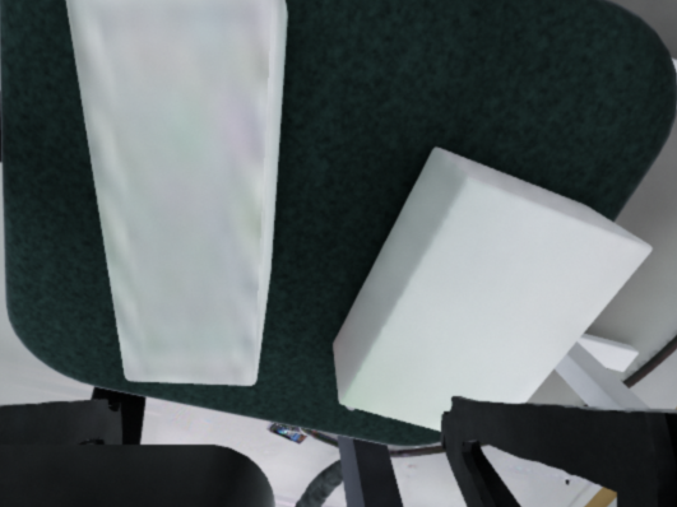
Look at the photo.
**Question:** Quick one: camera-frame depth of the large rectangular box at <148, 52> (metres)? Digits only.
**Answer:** 0.145

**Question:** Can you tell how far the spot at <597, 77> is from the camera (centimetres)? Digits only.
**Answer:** 31.7

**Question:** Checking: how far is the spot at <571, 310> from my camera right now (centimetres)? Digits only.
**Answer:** 30.8

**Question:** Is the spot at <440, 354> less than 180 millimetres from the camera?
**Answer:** No.

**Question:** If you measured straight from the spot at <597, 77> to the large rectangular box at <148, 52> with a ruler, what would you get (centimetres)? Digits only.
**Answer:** 31.5

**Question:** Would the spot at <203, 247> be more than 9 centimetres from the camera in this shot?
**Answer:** Yes.

